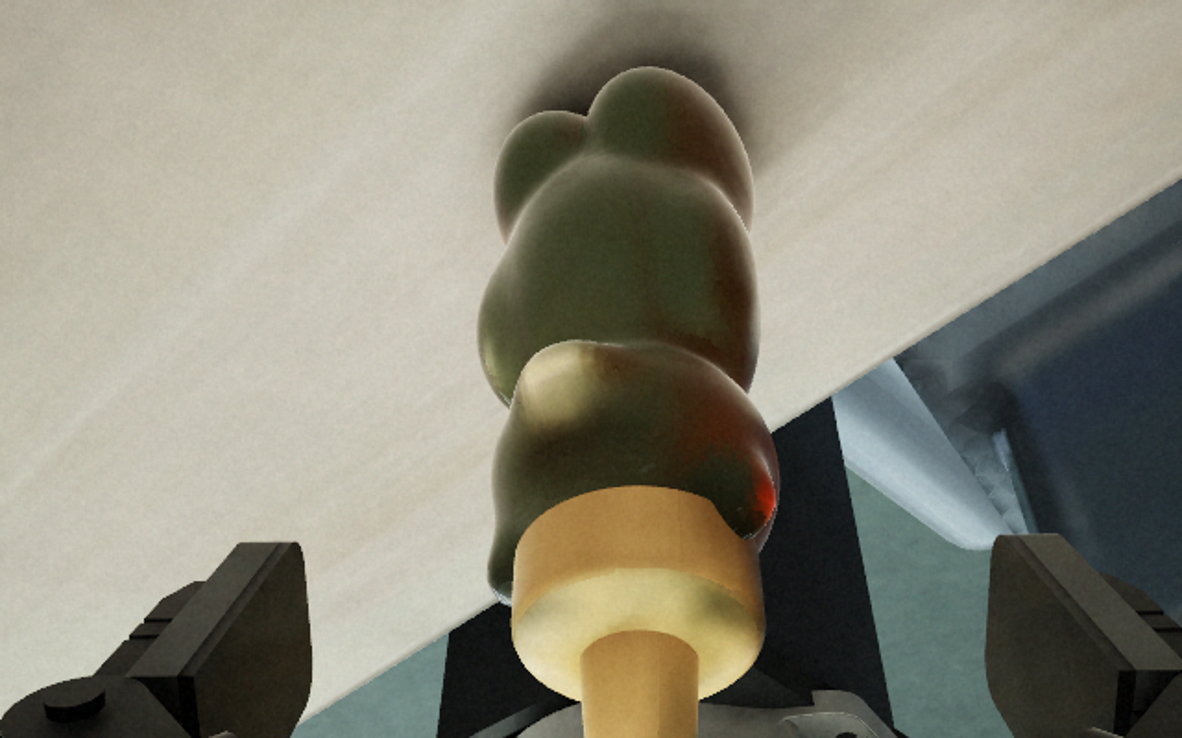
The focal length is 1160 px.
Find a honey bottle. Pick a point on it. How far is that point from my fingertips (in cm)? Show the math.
Where the fingertips would meet: pixel (644, 588), depth ≈ 15.2 cm
Honey bottle: pixel (573, 312), depth ≈ 21.4 cm
Forward = object depth - fingertip depth = 21.4 - 15.2 = 6.2 cm
Right of the fingertips ≈ -1.0 cm
Down from the fingertips ≈ -3.9 cm
Distance = √(forward² + right² + down²) = √(6.2² + (-1.0)² + (-3.9)²) = 7.4 cm
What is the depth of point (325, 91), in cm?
27.1
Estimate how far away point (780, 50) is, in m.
0.262
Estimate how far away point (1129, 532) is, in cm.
43.8
